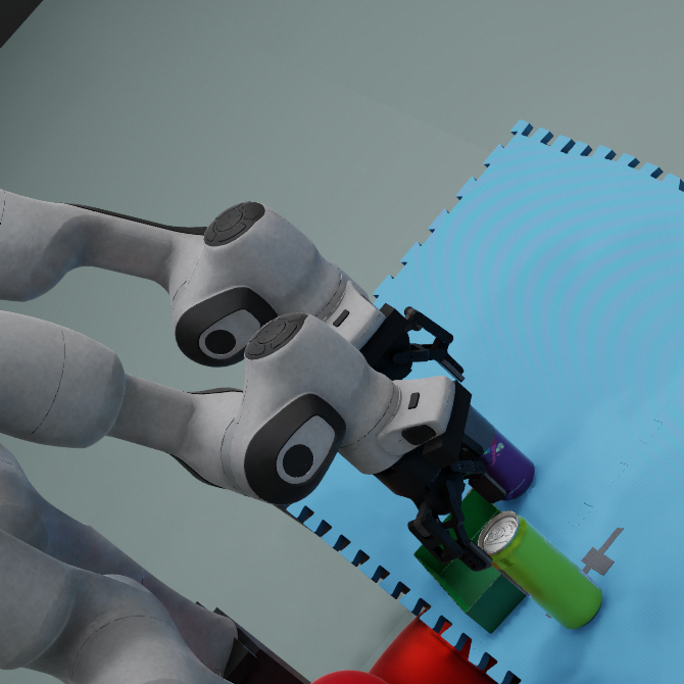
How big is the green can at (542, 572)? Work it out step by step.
Actual size ≈ 15.2 cm
Endpoints: (487, 522), (593, 618)
Size in the image = √((593 − 487)² + (618 − 522)²) = 143 px
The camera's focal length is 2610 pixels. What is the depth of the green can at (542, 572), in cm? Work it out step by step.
Distance from the camera = focal length × actual size ÷ size in the image = 2610 × 15.2 ÷ 143 = 277.4 cm
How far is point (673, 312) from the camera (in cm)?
299.5
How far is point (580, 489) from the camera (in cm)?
289.5
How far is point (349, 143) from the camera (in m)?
4.71
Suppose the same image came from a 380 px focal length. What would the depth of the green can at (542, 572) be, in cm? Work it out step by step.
Distance from the camera = focal length × actual size ÷ size in the image = 380 × 15.2 ÷ 143 = 40.4 cm
